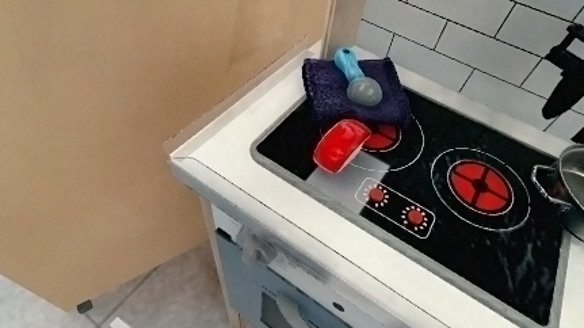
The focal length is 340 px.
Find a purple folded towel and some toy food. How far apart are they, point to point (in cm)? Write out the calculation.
Purple folded towel: pixel (327, 90), depth ~ 35.2 cm
Toy food: pixel (352, 132), depth ~ 29.4 cm
Offset across the image ~ 5.3 cm
Depth offset = 35.2 - 29.4 = 5.8 cm
Distance = sqrt(offset across the image**2 + depth offset**2) = sqrt(5.3**2 + 5.8**2) = 7.9 cm
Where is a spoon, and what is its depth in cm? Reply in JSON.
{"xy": [371, 90], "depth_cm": 33.9}
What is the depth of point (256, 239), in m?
0.303
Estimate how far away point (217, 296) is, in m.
0.885
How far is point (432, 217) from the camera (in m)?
0.286
